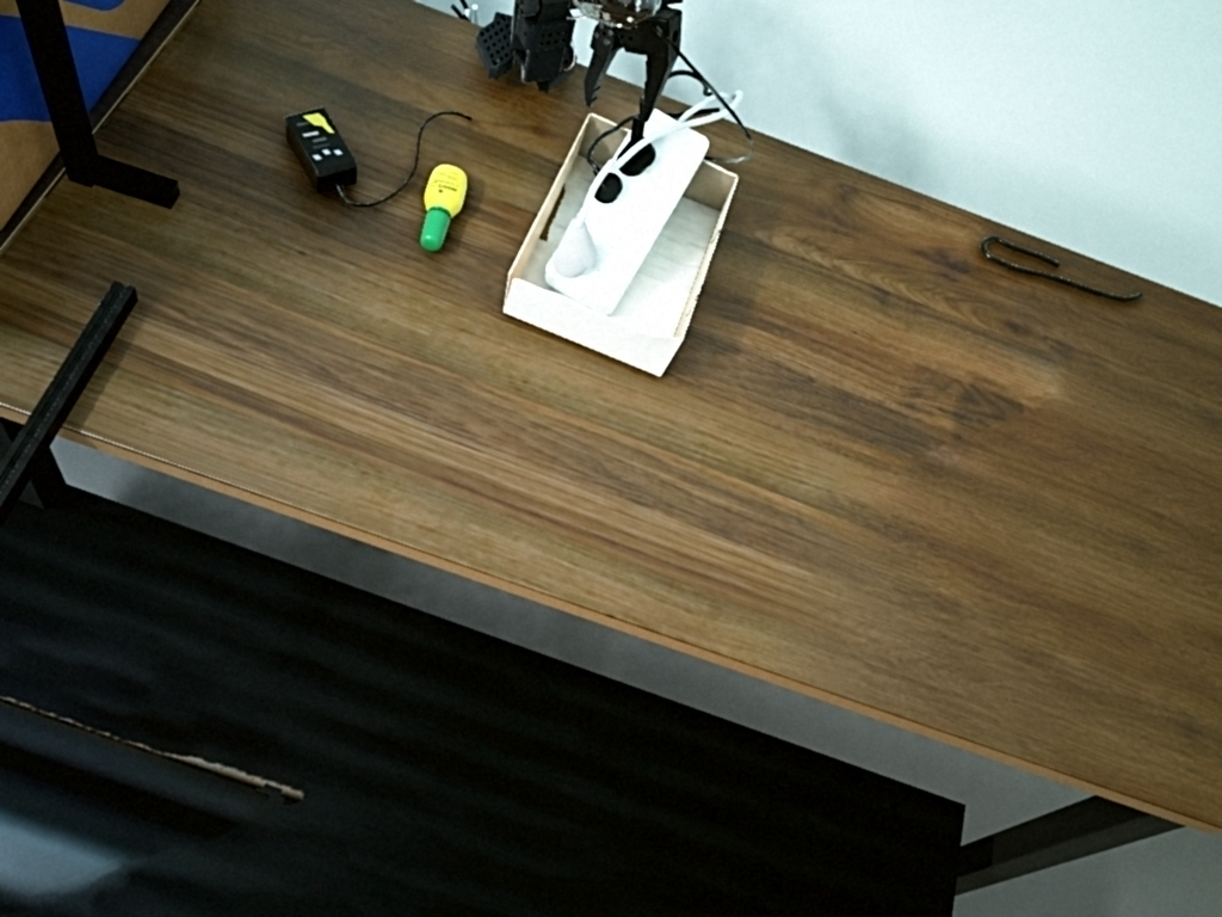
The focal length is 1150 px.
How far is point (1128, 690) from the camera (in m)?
1.060
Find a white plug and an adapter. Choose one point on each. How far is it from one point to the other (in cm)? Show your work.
White plug: at (581, 246), depth ≈ 107.9 cm
Adapter: at (310, 147), depth ≈ 111.8 cm
Gap across the image ≈ 28.5 cm
Depth gap = 111.8 - 107.9 = 3.9 cm
Total distance = √(gap across the image² + depth gap²) = √(28.5² + 3.9²) = 28.8 cm
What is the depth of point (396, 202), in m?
1.150
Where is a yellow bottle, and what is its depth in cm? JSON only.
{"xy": [450, 190], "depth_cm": 113.8}
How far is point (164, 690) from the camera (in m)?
1.172
